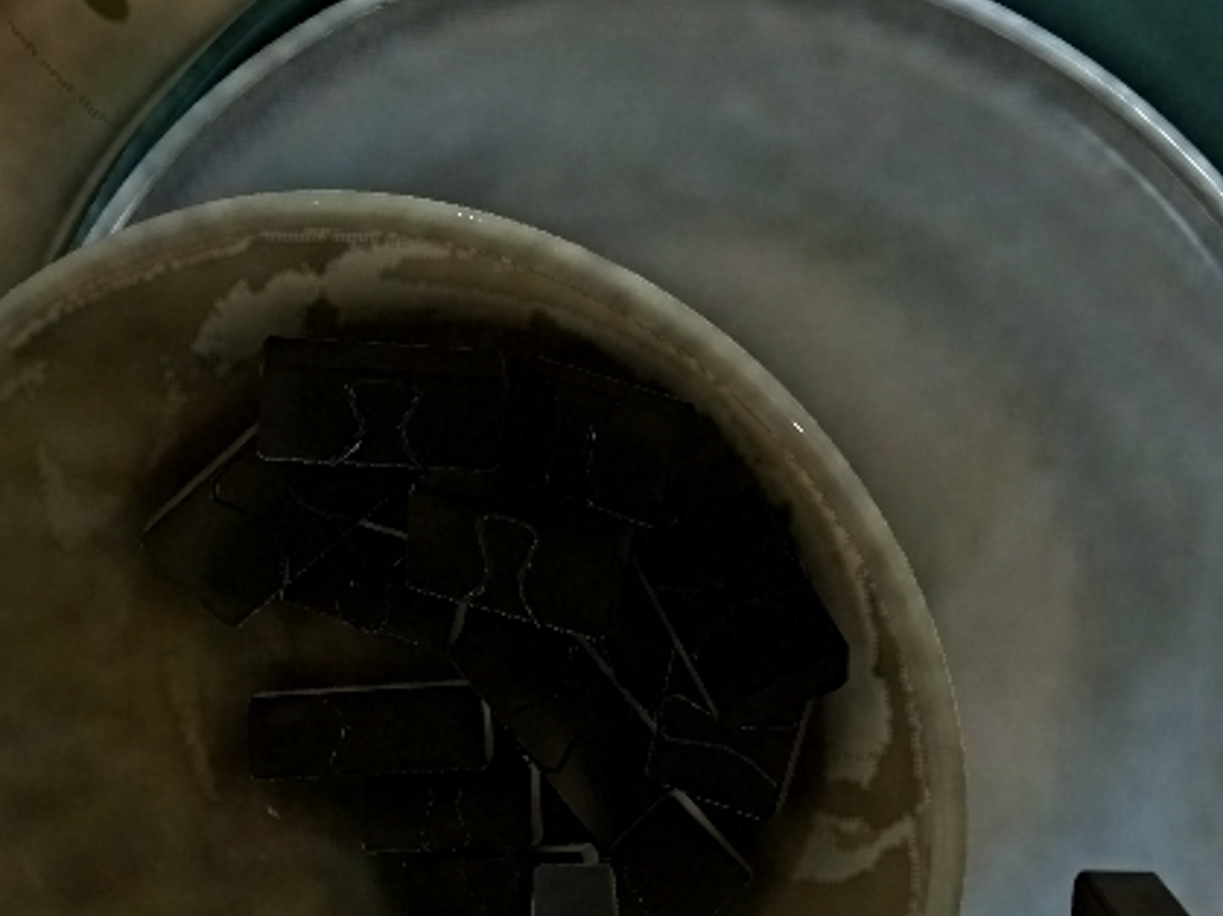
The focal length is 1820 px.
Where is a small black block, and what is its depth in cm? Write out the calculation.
Location: (334, 418)
Edges: (259, 396), (504, 411)
Size in the image = √((504 − 259)² + (411 − 396)²) = 245 px
Physical size ≈ 3.5 cm
Depth = focal length × physical size ÷ size in the image = 1820 × 3.5 ÷ 245 = 26.0 cm
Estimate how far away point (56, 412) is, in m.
0.261
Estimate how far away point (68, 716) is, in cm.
29.4
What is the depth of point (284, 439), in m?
0.267
